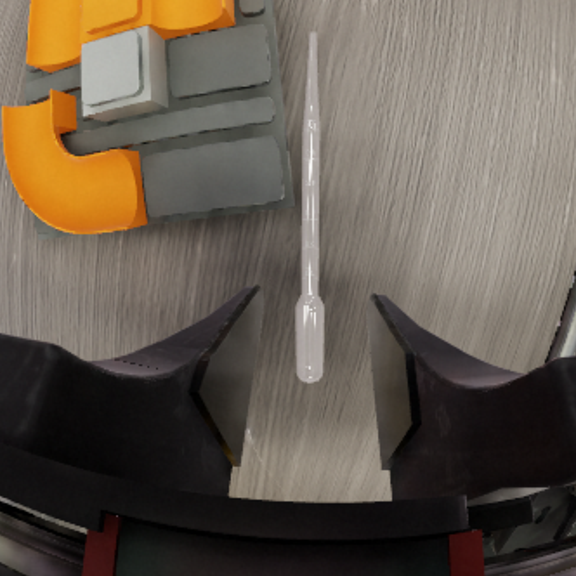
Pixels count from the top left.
| the point at (214, 450) camera distance | 0.099 metres |
| measured depth of the clear tube at (307, 342) | 0.172 metres |
| the point at (42, 176) distance from viewpoint | 0.158 metres |
| straight-line distance the clear tube at (307, 342) to the gray ridged block at (183, 136) | 0.101 metres |
| camera range to the gray ridged block at (183, 136) | 0.154 metres |
| camera-to-point at (328, 464) distance | 0.204 metres |
| est. distance the point at (42, 176) to the point at (214, 450) | 0.143 metres |
| line length the point at (575, 238) to the point at (209, 56) | 0.191 metres |
